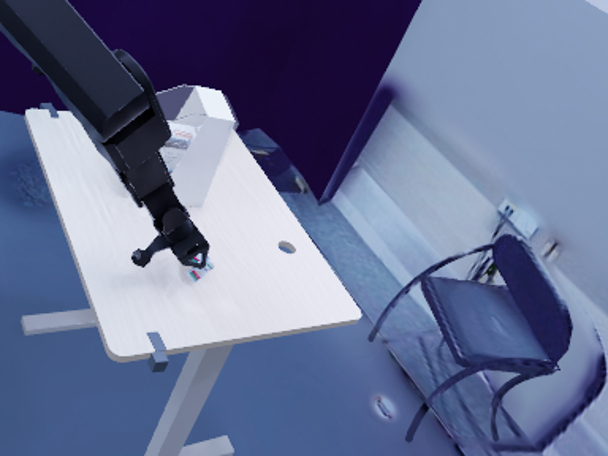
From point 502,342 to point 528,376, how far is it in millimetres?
135

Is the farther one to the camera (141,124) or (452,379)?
(452,379)

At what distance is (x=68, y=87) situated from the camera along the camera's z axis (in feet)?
2.70

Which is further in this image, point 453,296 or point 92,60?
point 453,296

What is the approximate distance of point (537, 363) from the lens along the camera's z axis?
1972 millimetres

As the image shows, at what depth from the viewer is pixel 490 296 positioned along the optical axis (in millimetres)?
2249

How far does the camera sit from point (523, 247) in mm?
2231

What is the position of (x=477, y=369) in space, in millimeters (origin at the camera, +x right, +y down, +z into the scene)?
(553, 452, 1923)

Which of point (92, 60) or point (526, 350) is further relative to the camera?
point (526, 350)

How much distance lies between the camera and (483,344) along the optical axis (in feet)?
6.61

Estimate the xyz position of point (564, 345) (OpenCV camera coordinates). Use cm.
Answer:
(85.8, 38.9, 198.5)

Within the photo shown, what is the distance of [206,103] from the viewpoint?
4.505 ft

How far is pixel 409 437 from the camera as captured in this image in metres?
2.12

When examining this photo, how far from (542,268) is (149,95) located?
1.67m

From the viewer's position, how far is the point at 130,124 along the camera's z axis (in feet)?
2.99

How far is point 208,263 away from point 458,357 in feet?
3.37

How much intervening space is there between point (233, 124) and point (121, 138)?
49.1 centimetres
